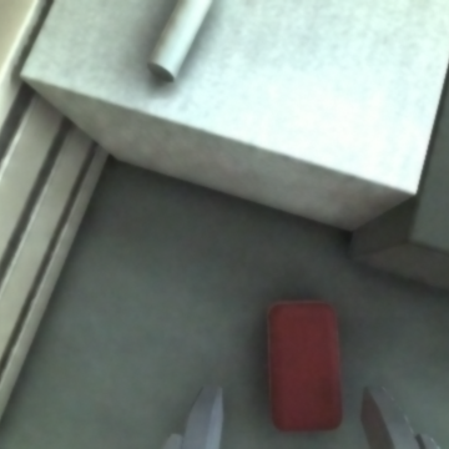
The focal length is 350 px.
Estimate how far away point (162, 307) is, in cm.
15.8
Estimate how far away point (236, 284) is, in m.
0.16
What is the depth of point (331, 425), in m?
0.12
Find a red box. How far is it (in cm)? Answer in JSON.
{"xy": [308, 337], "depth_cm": 12.7}
